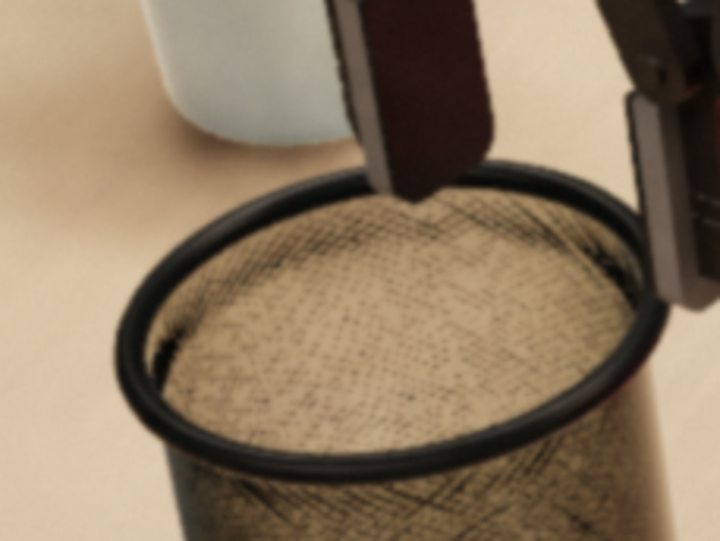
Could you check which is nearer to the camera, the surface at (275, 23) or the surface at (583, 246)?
the surface at (583, 246)
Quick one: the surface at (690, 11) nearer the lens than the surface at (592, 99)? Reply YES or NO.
YES
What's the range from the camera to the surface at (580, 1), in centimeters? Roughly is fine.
113 centimetres
